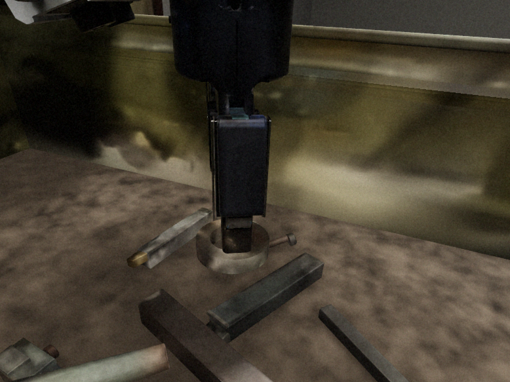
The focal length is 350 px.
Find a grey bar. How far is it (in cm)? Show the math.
Pixel: (284, 286)
Edges: (256, 281), (275, 309)
Apparent size = sqrt((275 - 256)^2 + (309 - 281)^2) = 34 px
Actual size ≈ 2.5 cm
Distance from the camera = focal length * actual size / apparent size = 350 * 2.5 / 34 = 25.7 cm
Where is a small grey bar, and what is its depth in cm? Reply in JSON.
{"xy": [341, 329], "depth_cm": 24.0}
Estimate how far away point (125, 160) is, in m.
0.459
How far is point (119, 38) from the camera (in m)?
0.375
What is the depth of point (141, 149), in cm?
43.9
